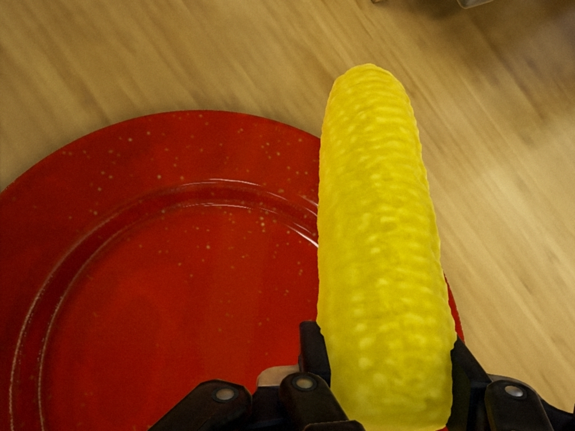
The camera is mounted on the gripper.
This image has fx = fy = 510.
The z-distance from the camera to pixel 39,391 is 9 in.
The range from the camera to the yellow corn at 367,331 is 6 in.
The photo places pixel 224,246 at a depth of 11 in.
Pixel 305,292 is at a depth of 11 in.
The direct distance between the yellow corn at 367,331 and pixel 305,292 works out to 5 in.
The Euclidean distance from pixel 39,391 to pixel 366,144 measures 7 in.
